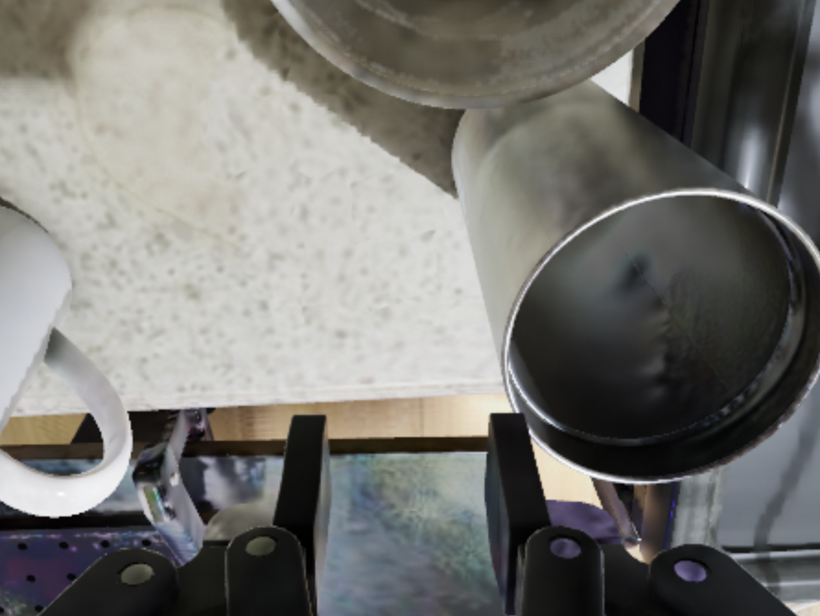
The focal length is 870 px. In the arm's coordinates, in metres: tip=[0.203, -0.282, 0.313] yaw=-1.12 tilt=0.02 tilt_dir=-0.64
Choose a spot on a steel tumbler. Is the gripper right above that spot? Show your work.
Steel tumbler: pixel (719, 297)
Going straight down, the gripper lands at: (389, 169)
Offset right in the picture ≈ 0.098 m
Offset up in the picture ≈ -0.003 m
Picture right, in the arm's axes = (cos(yaw), sin(yaw)) = (cos(-1.12), sin(-1.12)) = (0.436, -0.900)
Picture up, in the arm's axes = (-sin(yaw), cos(yaw)) = (0.900, 0.436)
Move = offset right × picture right + offset up × picture up = 0.098 × (0.436, -0.900) + (-0.003) × (0.900, 0.436) = (0.040, -0.090) m
New position = tip + move = (0.203, -0.282) + (0.040, -0.090) = (0.243, -0.372) m
Length of the move = √(0.040² + (-0.090)²) = 0.098 m
Lined up (within 0.02 m)? 0.098 ≥ 0.02, so no
